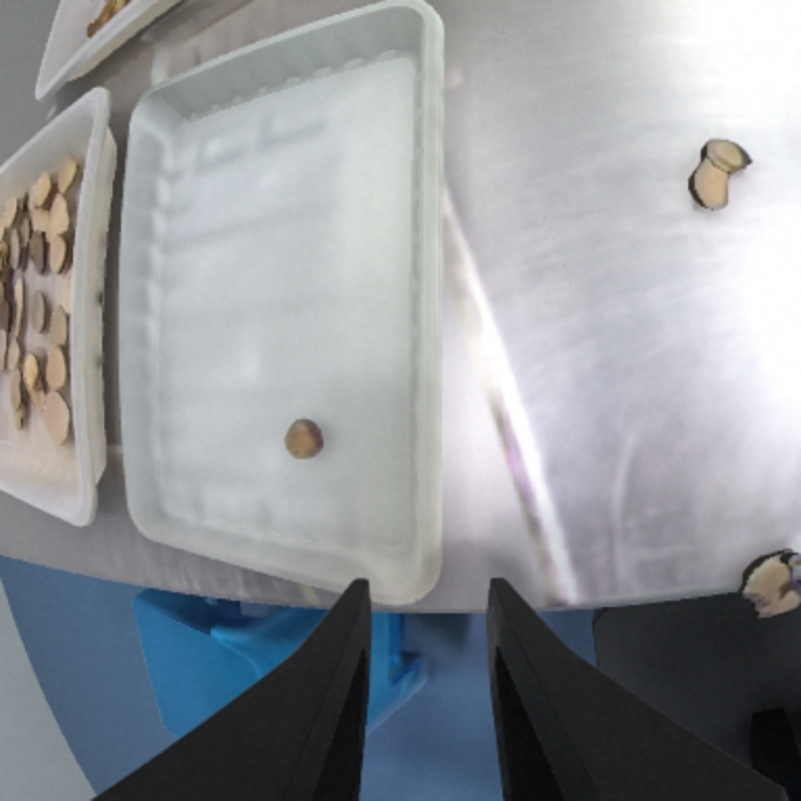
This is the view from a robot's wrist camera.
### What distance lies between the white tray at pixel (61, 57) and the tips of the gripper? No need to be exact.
0.35 metres

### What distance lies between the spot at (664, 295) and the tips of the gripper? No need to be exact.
0.09 metres

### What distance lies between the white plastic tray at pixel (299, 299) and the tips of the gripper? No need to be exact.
0.10 metres

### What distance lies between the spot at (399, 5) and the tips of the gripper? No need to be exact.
0.16 metres

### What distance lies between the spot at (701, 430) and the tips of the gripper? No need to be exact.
0.08 metres

